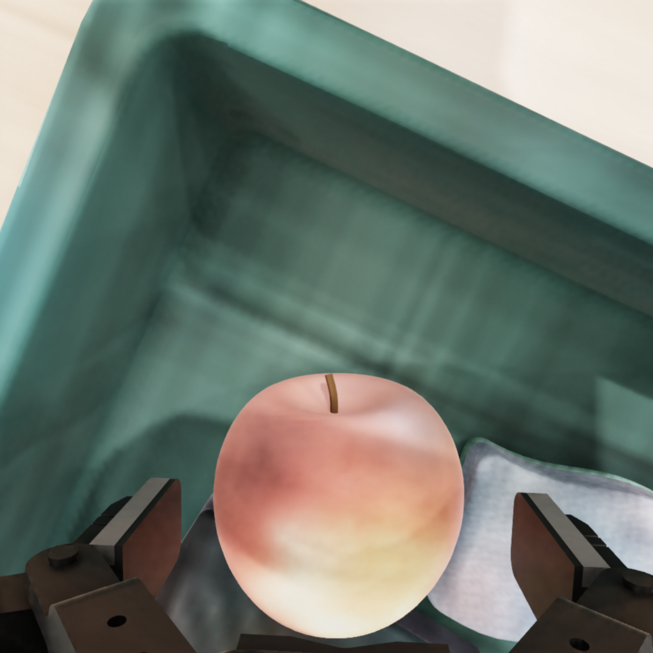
1. From the camera's point of view, which is nearer: the round fruit located at [377, 482] or the point at [109, 449]?
Comparing the round fruit located at [377, 482] and the point at [109, 449], the smaller distance from the camera belongs to the round fruit located at [377, 482].
2. Quick one: the point at [474, 292] nearer the lens than the point at [553, 136]?
No
3. How far does the point at [611, 173] lie from the point of view of this shot, in inches?
Measured from the camera, the point at [611, 173] is 4.8 inches away.
4. What's the camera depth reading for the point at [306, 409], in inches?
The point at [306, 409] appears at a camera distance of 6.0 inches.
